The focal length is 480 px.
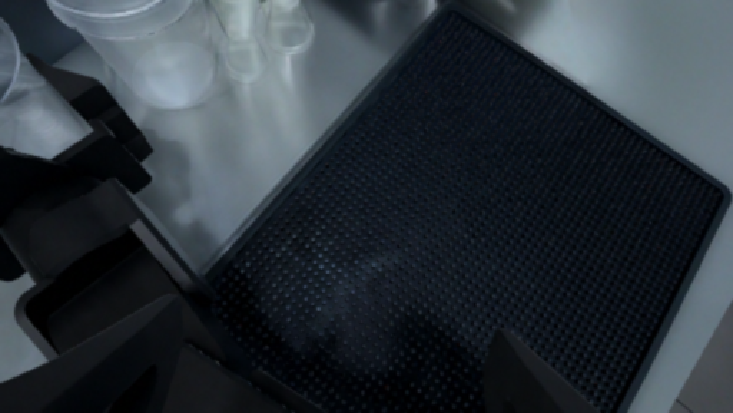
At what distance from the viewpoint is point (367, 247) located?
1.217ft

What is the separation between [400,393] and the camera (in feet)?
1.135

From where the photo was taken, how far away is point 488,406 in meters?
0.108

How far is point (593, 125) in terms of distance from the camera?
0.426 meters

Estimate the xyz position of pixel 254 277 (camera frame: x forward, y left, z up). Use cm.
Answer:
(36.3, 8.4, -5.3)

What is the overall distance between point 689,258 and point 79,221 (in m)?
0.435

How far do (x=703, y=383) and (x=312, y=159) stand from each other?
1362 millimetres

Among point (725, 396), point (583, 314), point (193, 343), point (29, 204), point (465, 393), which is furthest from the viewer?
point (725, 396)

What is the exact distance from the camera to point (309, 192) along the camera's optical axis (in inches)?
15.27

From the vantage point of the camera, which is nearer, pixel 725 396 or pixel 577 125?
pixel 577 125

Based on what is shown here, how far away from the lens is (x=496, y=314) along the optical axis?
369mm

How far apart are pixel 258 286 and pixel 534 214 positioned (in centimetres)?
22.8

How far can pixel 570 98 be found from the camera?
428mm

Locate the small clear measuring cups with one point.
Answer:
[297, 32]

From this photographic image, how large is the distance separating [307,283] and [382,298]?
58mm

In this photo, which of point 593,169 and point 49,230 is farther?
point 593,169

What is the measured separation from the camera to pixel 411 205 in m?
0.384

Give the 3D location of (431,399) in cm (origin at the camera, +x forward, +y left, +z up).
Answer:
(34.5, -4.6, -13.7)
